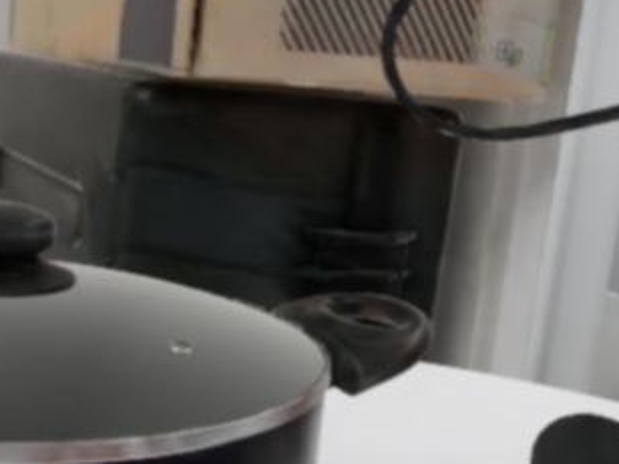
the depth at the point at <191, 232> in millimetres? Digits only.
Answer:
1066
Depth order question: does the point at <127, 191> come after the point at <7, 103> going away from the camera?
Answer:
No.
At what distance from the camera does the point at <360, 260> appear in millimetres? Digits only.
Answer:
1136
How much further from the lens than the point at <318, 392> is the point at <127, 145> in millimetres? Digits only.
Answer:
636
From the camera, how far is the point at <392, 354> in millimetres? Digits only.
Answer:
476
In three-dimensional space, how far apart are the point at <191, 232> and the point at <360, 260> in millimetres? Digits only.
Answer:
170
